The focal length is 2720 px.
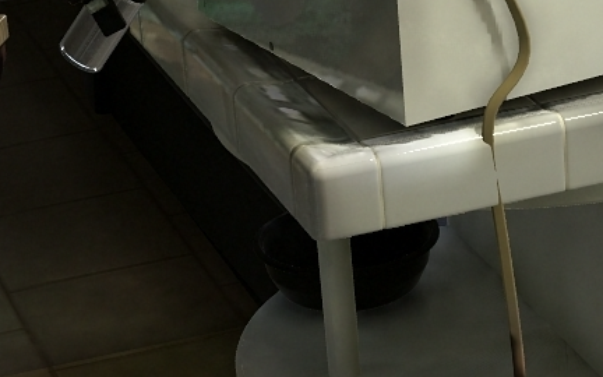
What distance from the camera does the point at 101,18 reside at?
234.0cm

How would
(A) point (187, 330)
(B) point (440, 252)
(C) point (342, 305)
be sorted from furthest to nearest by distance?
(A) point (187, 330), (B) point (440, 252), (C) point (342, 305)

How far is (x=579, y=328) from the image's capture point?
7.993ft

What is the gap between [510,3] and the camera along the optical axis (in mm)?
2073

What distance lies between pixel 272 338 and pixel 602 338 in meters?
0.328

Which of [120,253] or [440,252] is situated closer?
[440,252]

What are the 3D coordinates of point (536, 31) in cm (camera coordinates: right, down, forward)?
(18.3, -12.2, 211.1)

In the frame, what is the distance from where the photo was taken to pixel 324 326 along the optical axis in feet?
8.376

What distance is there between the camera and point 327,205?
2073 mm

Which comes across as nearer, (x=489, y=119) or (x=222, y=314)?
(x=489, y=119)

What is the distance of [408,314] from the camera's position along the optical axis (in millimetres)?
2560

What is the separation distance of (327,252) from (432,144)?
0.330 metres

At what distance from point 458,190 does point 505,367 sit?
1.233ft

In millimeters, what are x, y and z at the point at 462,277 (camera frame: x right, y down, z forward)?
(156, 86, 2629)

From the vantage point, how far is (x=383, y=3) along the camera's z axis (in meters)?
2.064

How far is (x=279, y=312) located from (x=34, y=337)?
1494 mm

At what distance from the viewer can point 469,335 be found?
2506 mm

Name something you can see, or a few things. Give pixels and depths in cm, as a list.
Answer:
- small jar (81, 49): 235.9 cm
